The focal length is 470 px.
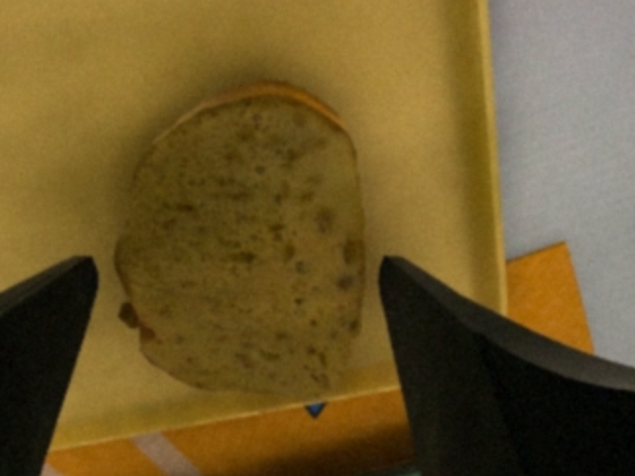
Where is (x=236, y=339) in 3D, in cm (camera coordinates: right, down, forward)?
(-2.9, 3.5, 16.3)

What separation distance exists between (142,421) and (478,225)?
16.3 cm

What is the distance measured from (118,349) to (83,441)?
2.11 inches

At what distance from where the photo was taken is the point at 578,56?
0.145m

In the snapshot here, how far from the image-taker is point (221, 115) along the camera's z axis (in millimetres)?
118

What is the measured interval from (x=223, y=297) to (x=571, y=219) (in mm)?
125

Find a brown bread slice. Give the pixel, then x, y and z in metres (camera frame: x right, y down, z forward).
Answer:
(191,262), at (-0.040, 0.007, 0.143)

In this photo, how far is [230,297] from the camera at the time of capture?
15.3cm

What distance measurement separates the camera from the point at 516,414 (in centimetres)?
8.6

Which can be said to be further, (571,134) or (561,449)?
(571,134)

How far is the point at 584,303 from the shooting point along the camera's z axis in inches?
8.00

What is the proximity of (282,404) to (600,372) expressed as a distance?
0.147m

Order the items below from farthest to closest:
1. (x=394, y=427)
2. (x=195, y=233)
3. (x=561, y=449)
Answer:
1. (x=394, y=427)
2. (x=195, y=233)
3. (x=561, y=449)

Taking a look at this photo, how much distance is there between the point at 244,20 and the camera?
0.411 feet

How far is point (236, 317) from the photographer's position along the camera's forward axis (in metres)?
0.158

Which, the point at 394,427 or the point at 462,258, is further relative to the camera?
the point at 394,427

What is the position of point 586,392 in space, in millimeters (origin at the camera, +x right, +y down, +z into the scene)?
(35, 20, 69)

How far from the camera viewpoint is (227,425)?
0.229 meters
